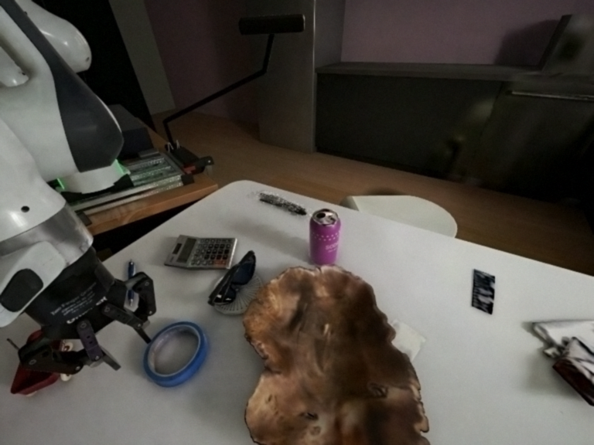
Who's farther from the camera here, the black strip at (479, 300) or the blue tape roll at (192, 369)? Format: JSON
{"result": "black strip"}
Who's farther from the camera here, the dark glasses at (235, 277) or the brown wooden dish at (301, 338)? Format: JSON
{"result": "dark glasses"}
Who's farther from the camera here, the silver calculator at (223, 249) or the surface at (163, 208)? Format: JSON
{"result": "surface at (163, 208)"}
Who's farther from the camera here, the purple soda can at (323, 236) or the surface at (442, 214)? Format: JSON
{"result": "surface at (442, 214)"}
